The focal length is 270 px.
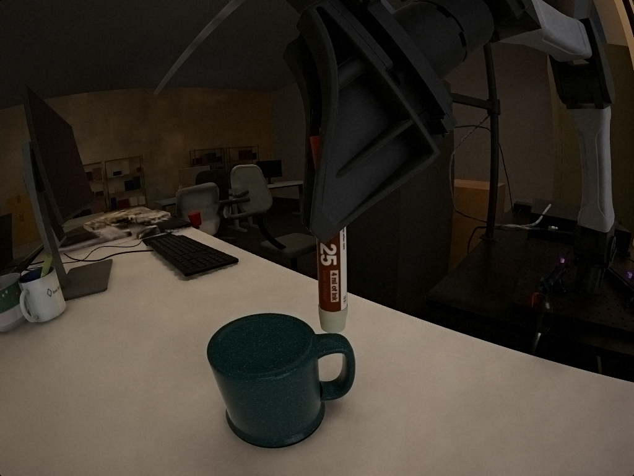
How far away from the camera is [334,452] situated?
0.190 meters

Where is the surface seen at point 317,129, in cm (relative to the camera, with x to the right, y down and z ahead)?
(0.1, -6.4, 15.3)

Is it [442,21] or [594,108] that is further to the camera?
[594,108]

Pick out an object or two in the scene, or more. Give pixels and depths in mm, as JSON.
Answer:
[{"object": "chair", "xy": [256, 196], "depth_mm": 1611}, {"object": "white mug", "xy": [45, 289], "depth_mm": 346}, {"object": "monitor", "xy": [44, 155], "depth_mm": 310}, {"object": "keyboard", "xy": [176, 250], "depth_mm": 752}, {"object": "dark teal mug", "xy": [282, 406], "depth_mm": 186}]

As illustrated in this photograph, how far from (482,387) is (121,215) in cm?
207.2

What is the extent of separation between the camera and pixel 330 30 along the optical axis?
10.6 centimetres

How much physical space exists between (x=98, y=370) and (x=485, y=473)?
18.44 inches

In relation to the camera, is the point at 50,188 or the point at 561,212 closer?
the point at 50,188

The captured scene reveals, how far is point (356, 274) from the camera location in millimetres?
1605

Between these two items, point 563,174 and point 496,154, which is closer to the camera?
point 496,154

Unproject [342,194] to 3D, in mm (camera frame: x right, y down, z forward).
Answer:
(13, -23, 141)

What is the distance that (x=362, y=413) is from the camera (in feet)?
0.767

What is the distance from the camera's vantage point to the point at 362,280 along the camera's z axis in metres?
1.579

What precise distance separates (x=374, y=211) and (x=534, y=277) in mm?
1033

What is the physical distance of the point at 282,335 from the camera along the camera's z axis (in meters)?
0.228

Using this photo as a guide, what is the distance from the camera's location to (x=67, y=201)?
0.395 m

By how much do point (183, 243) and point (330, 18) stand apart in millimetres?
872

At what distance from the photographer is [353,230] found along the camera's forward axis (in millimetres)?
1546
